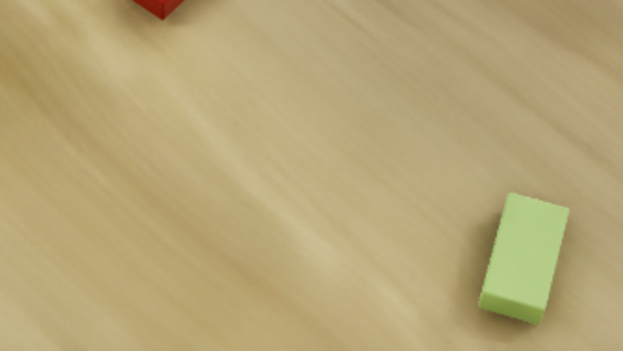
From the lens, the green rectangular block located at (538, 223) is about 0.98 m away.
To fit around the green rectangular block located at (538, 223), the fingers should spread 0.03 m.
